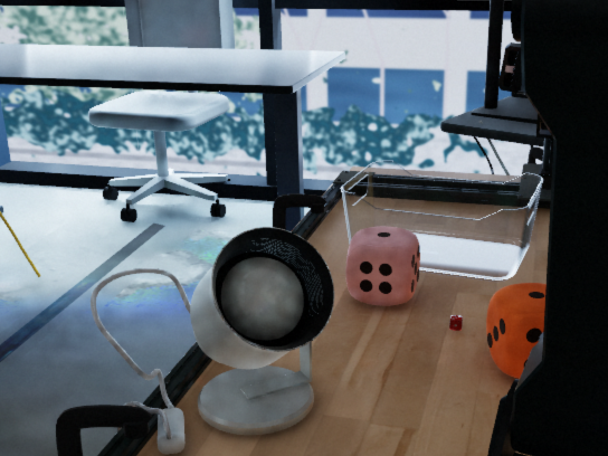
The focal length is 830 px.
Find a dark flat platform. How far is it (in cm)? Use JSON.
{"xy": [496, 125], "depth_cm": 204.2}
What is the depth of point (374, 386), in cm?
84.7
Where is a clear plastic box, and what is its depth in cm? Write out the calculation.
Location: (458, 235)
Edge pixels: (344, 212), (532, 229)
Size in pixels = sqrt((532 - 344)**2 + (229 - 212)**2) = 189 px
Physical size ~ 24.9 cm
Depth = focal length * physical size / size in pixels = 830 * 24.9 / 189 = 109.3 cm
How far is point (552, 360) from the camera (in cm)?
48.1
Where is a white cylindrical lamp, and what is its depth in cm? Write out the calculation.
Location: (287, 290)
Edge pixels: (205, 275), (257, 434)
Size in pixels = sqrt((257 - 205)**2 + (434 - 275)**2) = 167 px
Physical size ~ 15.8 cm
Depth = focal length * physical size / size in pixels = 830 * 15.8 / 167 = 78.5 cm
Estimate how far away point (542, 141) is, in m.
1.928
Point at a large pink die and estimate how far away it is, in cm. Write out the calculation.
Location: (368, 263)
Edge pixels: (379, 305), (386, 226)
Size in pixels = sqrt((386 - 379)**2 + (305 - 226)**2) = 79 px
Physical size ~ 10.1 cm
Depth = focal length * physical size / size in pixels = 830 * 10.1 / 79 = 106.1 cm
